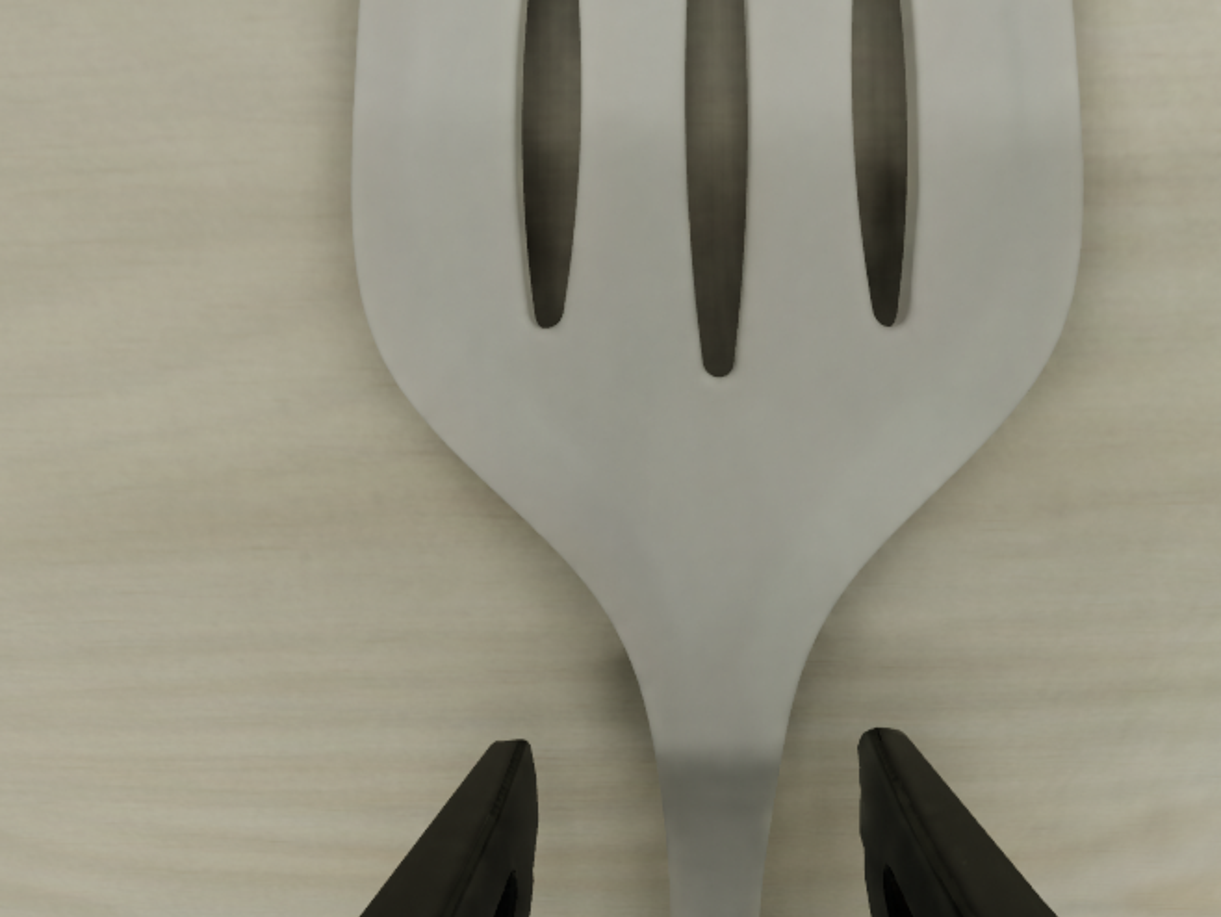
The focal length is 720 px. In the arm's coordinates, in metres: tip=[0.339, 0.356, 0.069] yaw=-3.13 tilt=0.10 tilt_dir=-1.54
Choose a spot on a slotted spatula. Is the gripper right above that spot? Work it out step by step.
Slotted spatula: at (633, 411)
Spot straight below the gripper: (691, 650)
Error right in the image ~ -0.006 m
Error up in the image ~ 0.050 m
Image right, in the arm's axes = (cos(yaw), sin(yaw)) = (cos(-3.13), sin(-3.13)) = (-1.000, -0.012)
Image up, in the arm's axes = (-sin(yaw), cos(yaw)) = (0.012, -1.000)
Move = error right * image right + error up * image up = -0.006 * (-1.000, -0.012) + 0.050 * (0.012, -1.000) = (0.007, -0.050) m
Target = tip + move = (0.339, 0.356) + (0.007, -0.050) = (0.346, 0.306) m
Distance to move = sqrt(0.007**2 + (-0.050)**2) = 0.050 m
Lined up (within 0.02 m)? 0.050 >= 0.02, so no
